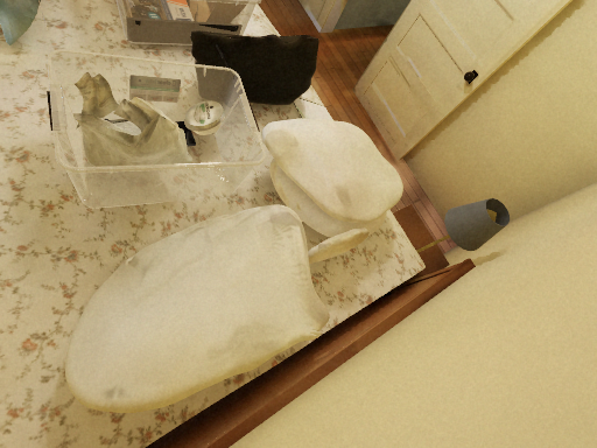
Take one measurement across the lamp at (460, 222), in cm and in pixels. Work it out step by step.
Actual size ≈ 17.1 cm
Edge pixels: (456, 206), (467, 250)
Size in pixels = √((467 - 456)² + (250 - 206)²) = 45 px
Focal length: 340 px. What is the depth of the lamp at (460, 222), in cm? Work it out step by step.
Distance from the camera = focal length × actual size / size in pixels = 340 × 17.1 / 45 = 129.2 cm
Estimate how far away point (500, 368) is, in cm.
45.3
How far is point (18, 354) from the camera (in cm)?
82.8
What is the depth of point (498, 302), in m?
0.723
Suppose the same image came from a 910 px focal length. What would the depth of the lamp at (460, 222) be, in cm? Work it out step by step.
Distance from the camera = focal length × actual size / size in pixels = 910 × 17.1 / 45 = 345.8 cm
